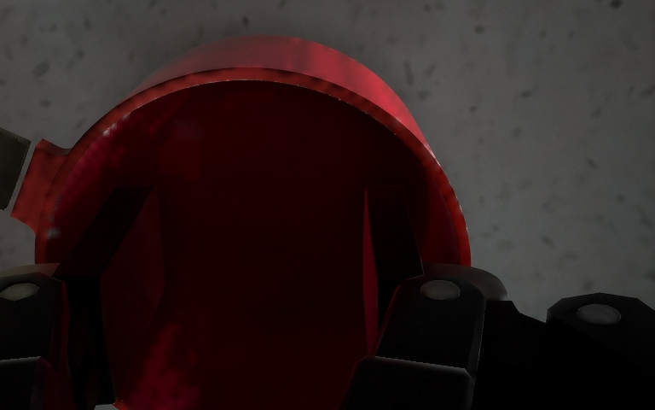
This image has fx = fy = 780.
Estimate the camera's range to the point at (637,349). 8.6 centimeters.
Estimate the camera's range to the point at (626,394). 8.4 centimeters.
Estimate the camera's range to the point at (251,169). 15.8 centimeters.
